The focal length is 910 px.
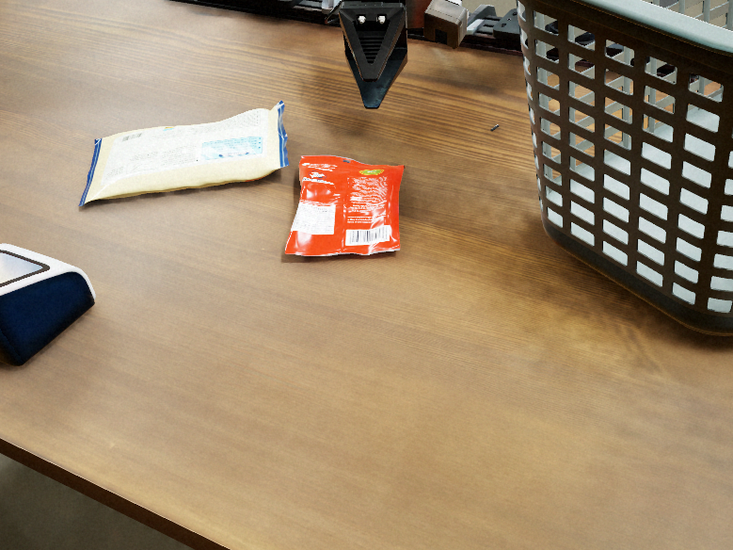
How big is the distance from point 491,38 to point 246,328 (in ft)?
1.815

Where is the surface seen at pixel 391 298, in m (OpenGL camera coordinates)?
(0.022, -0.020, -0.803)

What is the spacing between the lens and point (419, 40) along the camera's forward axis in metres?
1.196

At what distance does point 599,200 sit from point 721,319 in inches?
5.02

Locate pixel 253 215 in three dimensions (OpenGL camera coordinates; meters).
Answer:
(-0.115, 0.061, -0.922)

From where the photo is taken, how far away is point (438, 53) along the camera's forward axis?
116.3 cm

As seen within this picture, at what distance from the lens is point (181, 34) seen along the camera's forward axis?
4.215 feet

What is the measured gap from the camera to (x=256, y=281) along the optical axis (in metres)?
0.839

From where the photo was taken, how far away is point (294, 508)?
639mm

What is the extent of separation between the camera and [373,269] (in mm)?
836

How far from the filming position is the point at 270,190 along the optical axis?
95.3 centimetres

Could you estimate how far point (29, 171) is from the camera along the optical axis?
1.030 m

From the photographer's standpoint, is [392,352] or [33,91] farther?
[33,91]

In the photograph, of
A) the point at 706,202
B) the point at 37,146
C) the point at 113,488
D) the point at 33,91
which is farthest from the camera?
the point at 33,91

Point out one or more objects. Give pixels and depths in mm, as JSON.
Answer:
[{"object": "red candy bag", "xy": [333, 225], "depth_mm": 863}]

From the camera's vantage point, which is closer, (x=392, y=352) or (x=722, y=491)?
(x=722, y=491)

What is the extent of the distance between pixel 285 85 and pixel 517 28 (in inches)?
11.64

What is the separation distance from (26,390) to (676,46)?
22.17 inches
